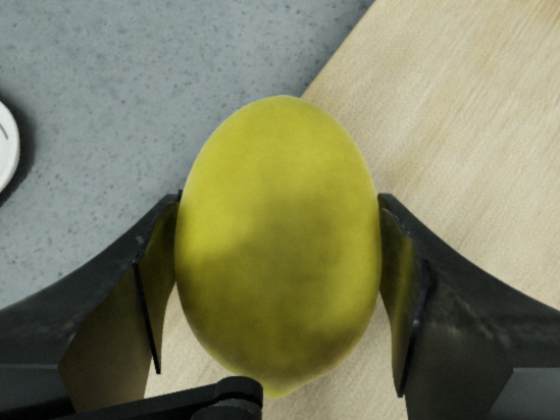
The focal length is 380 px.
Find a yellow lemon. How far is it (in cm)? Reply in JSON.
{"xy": [270, 290], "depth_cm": 8.6}
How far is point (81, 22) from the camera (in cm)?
21.7
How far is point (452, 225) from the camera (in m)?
0.173
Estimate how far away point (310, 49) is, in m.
0.212
